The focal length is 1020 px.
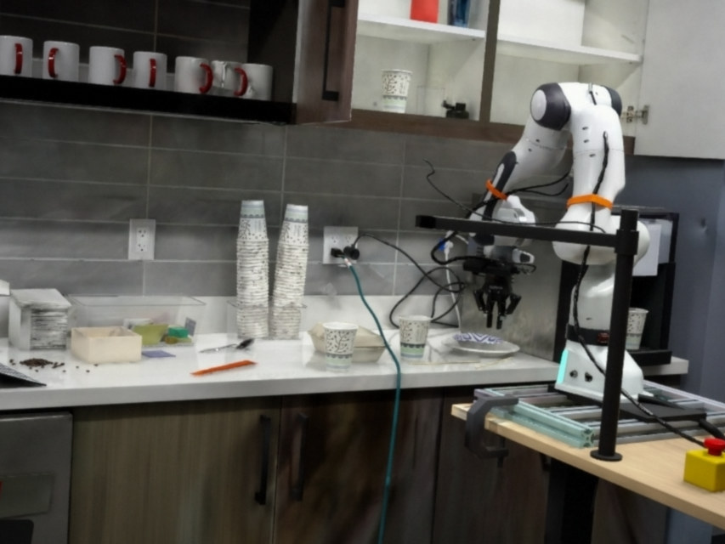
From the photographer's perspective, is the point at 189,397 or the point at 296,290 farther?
the point at 296,290

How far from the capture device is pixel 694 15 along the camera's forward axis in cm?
300.3

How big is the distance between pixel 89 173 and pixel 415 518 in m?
1.26

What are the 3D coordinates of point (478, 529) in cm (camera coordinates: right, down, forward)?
(31.4, 70.0, 277.2)

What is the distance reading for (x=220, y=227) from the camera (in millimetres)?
2935

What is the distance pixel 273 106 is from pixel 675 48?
1.28 meters

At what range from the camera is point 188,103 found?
8.223 ft

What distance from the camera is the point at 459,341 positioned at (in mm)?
2926

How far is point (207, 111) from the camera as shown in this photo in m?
2.53

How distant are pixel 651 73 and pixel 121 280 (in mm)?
1710

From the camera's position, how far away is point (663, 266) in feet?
9.64

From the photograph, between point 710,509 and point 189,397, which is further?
point 189,397

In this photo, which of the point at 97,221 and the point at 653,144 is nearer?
the point at 97,221

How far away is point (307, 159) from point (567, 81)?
989 mm

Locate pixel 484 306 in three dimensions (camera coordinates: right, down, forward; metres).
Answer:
(0.331, 0.093, 2.763)

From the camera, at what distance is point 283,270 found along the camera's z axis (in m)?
2.91

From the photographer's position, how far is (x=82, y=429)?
87.54 inches
